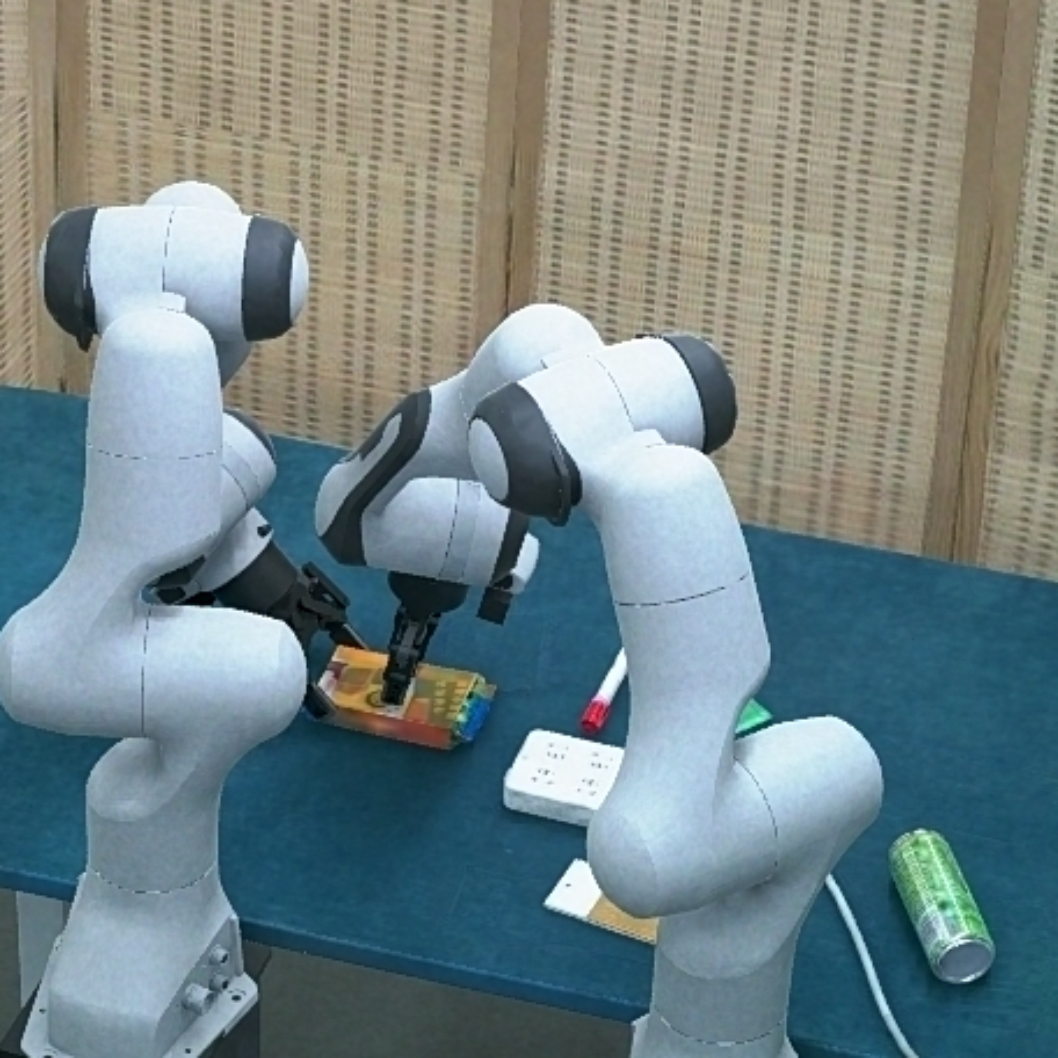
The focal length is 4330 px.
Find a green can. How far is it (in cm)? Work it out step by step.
Position in the image: (940, 878)
Edge pixels: (912, 919), (970, 893)
Apparent size = √((970 − 912)² + (919 − 893)²) = 64 px
True size ≈ 5.6 cm
Depth = focal length × true size ÷ apparent size = 4330 × 5.6 ÷ 64 = 378.9 cm
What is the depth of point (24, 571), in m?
4.206
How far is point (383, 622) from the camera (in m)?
4.145
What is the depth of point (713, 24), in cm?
431.3
